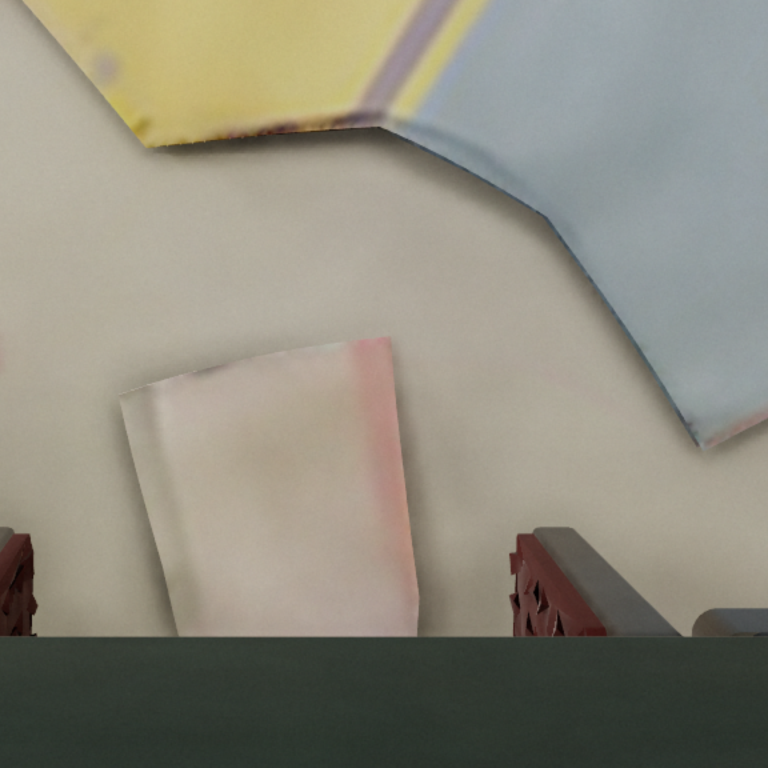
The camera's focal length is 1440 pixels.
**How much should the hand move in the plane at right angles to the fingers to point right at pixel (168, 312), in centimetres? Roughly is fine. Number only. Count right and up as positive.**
-1, 3

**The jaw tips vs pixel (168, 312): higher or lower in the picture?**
lower

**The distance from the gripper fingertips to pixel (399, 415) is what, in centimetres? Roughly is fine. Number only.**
4

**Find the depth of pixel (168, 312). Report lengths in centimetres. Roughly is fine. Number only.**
20

